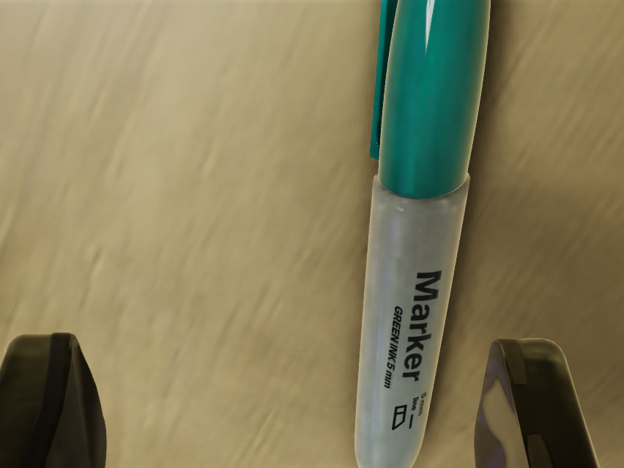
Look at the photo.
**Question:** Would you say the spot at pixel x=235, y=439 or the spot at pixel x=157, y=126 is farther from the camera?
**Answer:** The spot at pixel x=235, y=439.

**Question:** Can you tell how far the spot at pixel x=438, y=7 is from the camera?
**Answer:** 0.142 metres.

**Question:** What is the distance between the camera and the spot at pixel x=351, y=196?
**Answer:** 0.184 metres.

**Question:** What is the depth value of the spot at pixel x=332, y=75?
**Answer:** 0.169 metres.

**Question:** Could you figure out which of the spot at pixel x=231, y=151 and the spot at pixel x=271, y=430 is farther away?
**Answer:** The spot at pixel x=271, y=430.

